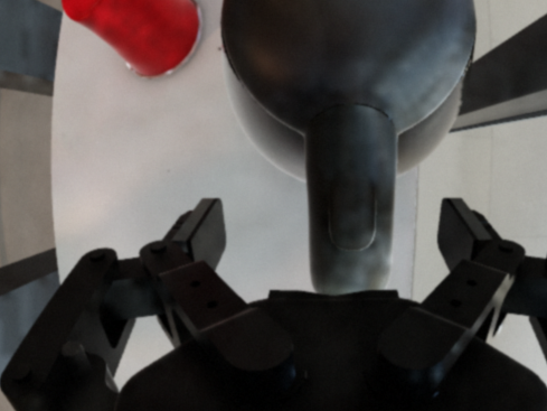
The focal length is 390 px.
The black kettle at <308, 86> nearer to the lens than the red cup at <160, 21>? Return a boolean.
True
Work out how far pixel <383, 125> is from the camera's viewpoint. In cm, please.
14.3 cm
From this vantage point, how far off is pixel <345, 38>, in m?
0.136 m
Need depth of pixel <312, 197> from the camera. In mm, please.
154 mm
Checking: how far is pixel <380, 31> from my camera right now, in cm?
13.4 cm
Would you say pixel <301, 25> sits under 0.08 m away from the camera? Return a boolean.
False
